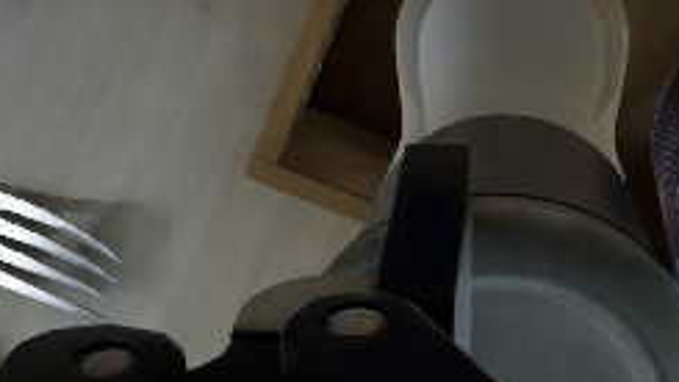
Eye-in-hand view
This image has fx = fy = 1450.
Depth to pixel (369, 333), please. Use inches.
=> Maybe 4.4 in.
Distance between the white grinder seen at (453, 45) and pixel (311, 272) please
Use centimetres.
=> 13.1 cm or so.
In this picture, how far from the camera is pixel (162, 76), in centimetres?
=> 40.5 cm or so.
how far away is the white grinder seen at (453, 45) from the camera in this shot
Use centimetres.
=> That's 30.8 cm.
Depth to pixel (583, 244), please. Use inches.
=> 7.5 in.
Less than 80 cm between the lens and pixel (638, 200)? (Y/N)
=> Y
